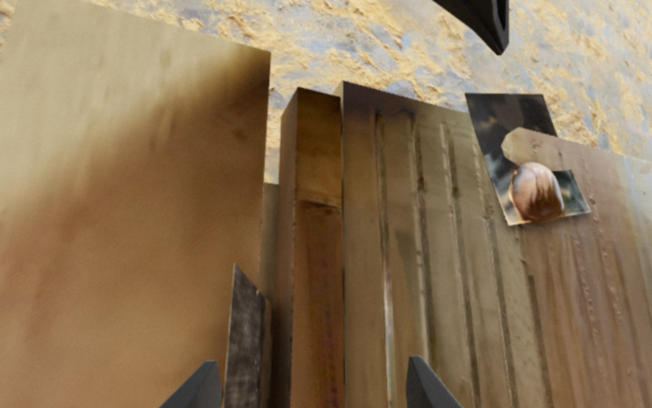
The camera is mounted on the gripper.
(1) How far away from the viewer does the long wooden offcut at 301,263 sit?
Solution: 25.0 centimeters
(2) How far away from the viewer does point 624,235 sit?
Solution: 37.3 centimeters
(3) How far away from the viewer does point 22,331 sit?
Solution: 19.5 centimeters
(4) How far away from the viewer does point 34,117 sit?
Solution: 22.8 centimeters
(5) How far away from the viewer does point 422,205 sit?
Solution: 30.4 centimeters
(6) How far away from the viewer does point 122,100 sit?
Solution: 24.8 centimeters
(7) Let me know whether point 586,279 is farther from the camera than 70 centimeters. Yes or no?
Solution: no
(8) From where this photo was taken, how far away is point 143,320?
Solution: 21.4 centimeters
